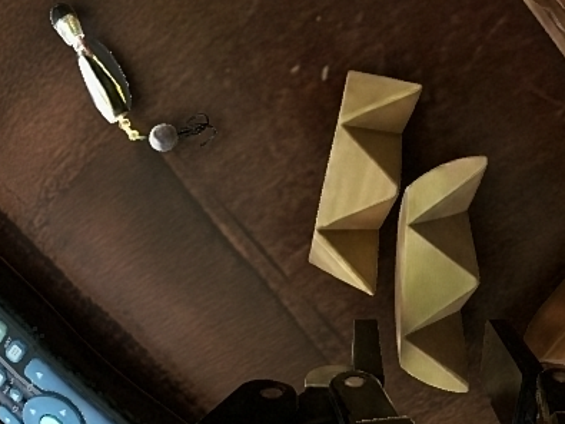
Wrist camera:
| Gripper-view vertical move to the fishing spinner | up |
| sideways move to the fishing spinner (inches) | 4.0 to the left |
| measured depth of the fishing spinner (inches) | 6.4 |
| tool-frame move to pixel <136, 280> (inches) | 3.9 to the left, 0.5 up and 0.9 forward |
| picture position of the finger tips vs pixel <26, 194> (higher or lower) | lower |
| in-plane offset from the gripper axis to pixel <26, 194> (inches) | 5.6 to the left and 1.8 up |
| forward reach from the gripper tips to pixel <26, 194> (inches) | 1.0 |
